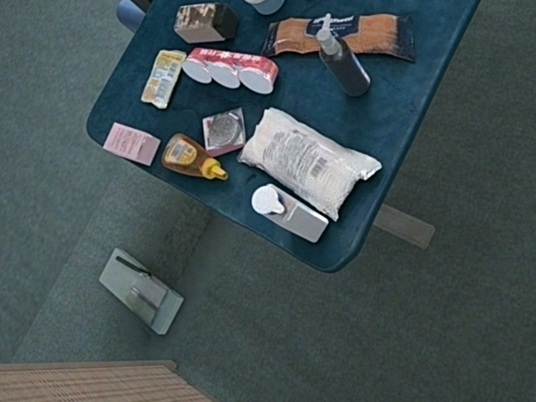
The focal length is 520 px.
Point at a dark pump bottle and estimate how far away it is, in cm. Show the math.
Position in the image: (342, 70)
Endpoints: (333, 75), (356, 59)
Size in pixels = √((356 − 333)² + (75 − 59)²) = 28 px
Physical size ≈ 4.5 cm
Distance = focal length × physical size ÷ size in pixels = 520 × 4.5 ÷ 28 = 83.6 cm
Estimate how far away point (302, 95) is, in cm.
96.9
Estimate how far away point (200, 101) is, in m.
1.075
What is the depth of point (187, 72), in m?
1.080
